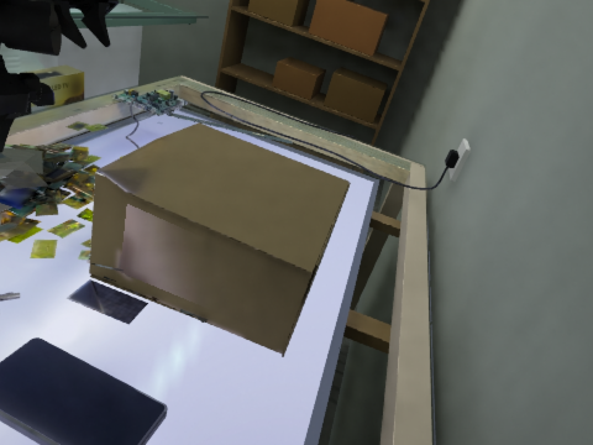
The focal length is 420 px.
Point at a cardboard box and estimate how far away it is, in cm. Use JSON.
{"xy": [164, 224], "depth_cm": 49.6}
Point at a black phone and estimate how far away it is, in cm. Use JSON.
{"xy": [30, 380], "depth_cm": 40.8}
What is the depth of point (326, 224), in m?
0.547
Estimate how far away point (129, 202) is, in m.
0.497
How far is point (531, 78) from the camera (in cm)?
75.1
